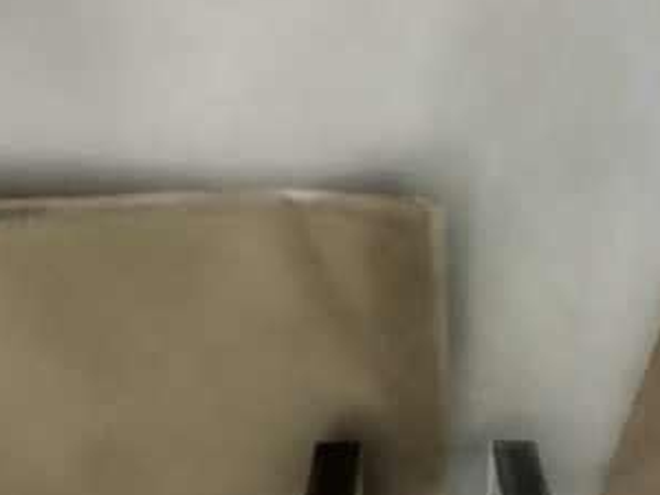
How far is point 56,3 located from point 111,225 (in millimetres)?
32

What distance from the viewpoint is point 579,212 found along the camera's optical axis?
133 millimetres

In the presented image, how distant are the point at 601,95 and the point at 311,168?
0.04 m

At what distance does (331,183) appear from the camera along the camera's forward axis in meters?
0.14

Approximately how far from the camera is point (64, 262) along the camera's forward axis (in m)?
0.14

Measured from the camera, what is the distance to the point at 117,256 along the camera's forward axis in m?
0.14

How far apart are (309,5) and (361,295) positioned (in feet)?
0.14

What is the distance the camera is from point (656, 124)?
12.8 cm

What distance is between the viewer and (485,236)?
13.5cm

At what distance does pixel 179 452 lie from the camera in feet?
0.48

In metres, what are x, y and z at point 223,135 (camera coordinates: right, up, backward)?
(-0.016, 0.017, -0.134)

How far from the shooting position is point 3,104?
13.5cm

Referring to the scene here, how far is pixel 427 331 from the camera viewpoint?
13.3 centimetres

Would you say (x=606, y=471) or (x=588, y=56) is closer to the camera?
(x=588, y=56)

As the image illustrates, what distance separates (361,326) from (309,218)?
0.02 m

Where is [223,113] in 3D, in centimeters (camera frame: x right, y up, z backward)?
(-1.6, 2.0, -13.3)

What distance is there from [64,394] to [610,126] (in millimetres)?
94

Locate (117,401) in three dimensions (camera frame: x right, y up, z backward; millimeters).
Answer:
(-34, -25, -144)

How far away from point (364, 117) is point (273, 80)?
0.047 feet
